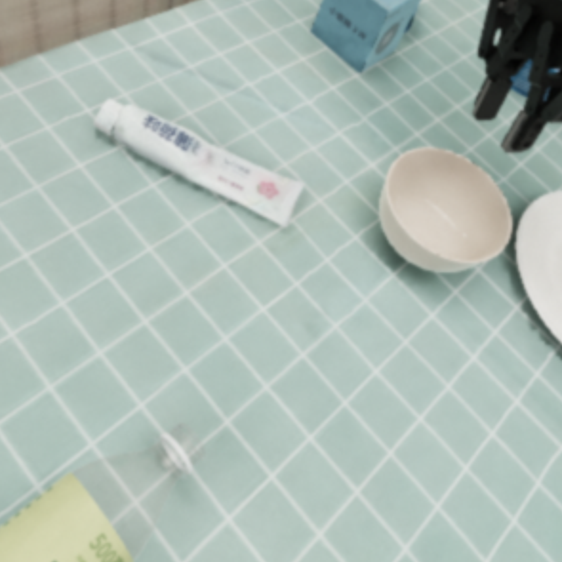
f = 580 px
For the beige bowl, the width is 12.0cm.
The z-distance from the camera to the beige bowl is 55.2cm.
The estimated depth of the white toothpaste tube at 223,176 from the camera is 50.3cm.
